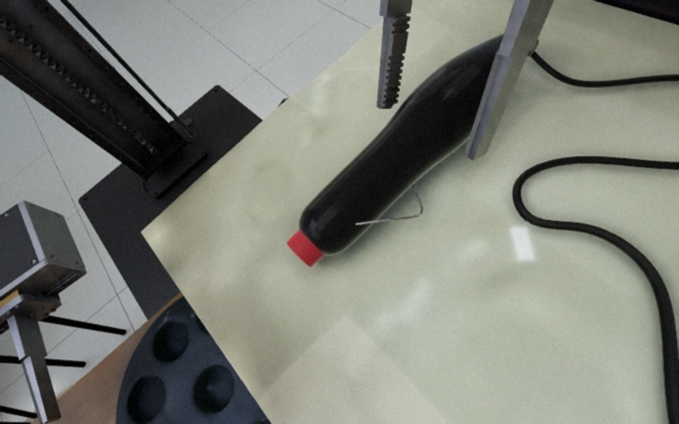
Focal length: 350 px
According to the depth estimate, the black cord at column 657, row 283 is 0.169 m from the camera.
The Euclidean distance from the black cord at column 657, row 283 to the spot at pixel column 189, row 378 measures 0.332 m.
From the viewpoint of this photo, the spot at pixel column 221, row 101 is 0.992 m away.
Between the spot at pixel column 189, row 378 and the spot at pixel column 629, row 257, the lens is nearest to the spot at pixel column 629, row 257.
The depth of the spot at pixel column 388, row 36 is 0.204 m.
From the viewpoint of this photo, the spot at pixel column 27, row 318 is 0.306 m away.
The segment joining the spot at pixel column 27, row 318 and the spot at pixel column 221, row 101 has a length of 0.800 m.
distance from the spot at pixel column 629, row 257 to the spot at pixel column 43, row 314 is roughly 0.449 m
